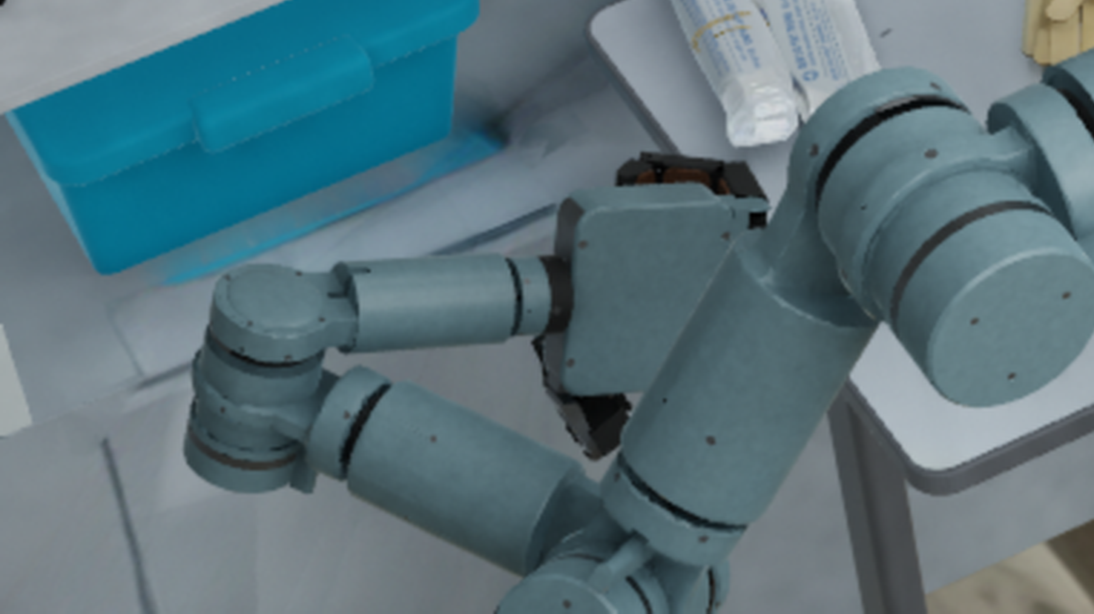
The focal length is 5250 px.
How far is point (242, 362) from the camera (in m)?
2.684
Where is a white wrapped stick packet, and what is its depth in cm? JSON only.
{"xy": [762, 84], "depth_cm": 321.1}
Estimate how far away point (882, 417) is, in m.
3.027
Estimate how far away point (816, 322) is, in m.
2.499
